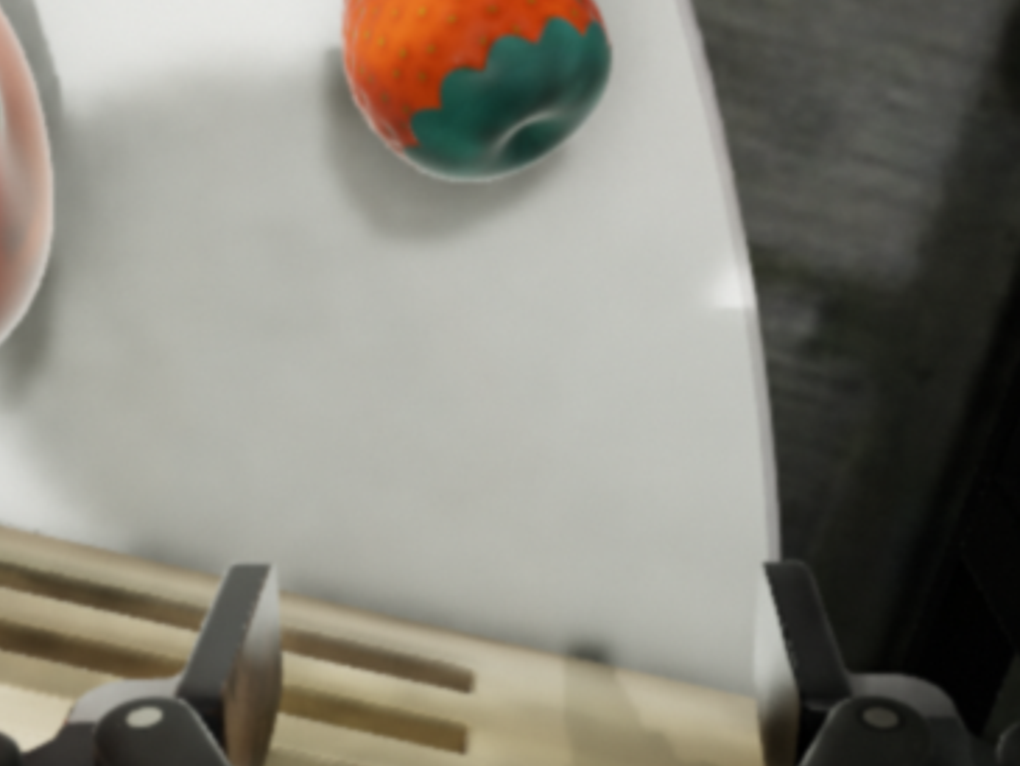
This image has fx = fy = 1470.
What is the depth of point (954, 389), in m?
1.067
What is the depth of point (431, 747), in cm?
25.9
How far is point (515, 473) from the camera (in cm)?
29.2
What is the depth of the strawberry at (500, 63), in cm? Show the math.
True size ≈ 4.5 cm
Edge pixels: (340, 24), (605, 90)
Size in pixels = √((605 − 340)² + (90 − 24)²) = 273 px
Depth = focal length × true size ÷ size in pixels = 1470 × 4.5 ÷ 273 = 24.2 cm
